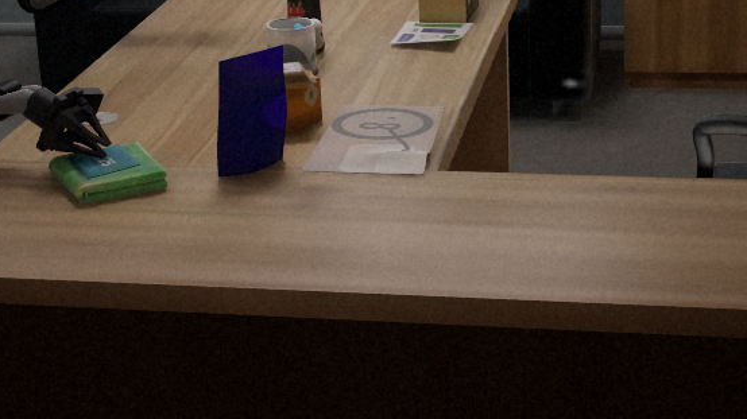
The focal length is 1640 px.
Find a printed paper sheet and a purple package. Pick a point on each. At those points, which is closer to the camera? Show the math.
Printed paper sheet: at (438, 35), depth: about 324.5 cm
Purple package: at (263, 107), depth: about 255.0 cm
Compare the depths: 255.0 < 324.5
Closer to the camera: purple package
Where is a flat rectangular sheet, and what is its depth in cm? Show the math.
Position in the image: (379, 127)
Edge pixels: (321, 138), (433, 140)
Size in pixels = sqrt((433 - 321)^2 + (140 - 138)^2) = 112 px
True size: about 18.8 cm
Depth = focal length * true size / size in pixels = 1640 * 18.8 / 112 = 275.3 cm
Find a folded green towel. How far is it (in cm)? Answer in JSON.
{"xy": [122, 181], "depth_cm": 249.1}
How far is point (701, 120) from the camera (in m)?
3.114
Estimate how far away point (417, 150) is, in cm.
260.9
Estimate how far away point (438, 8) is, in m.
3.329
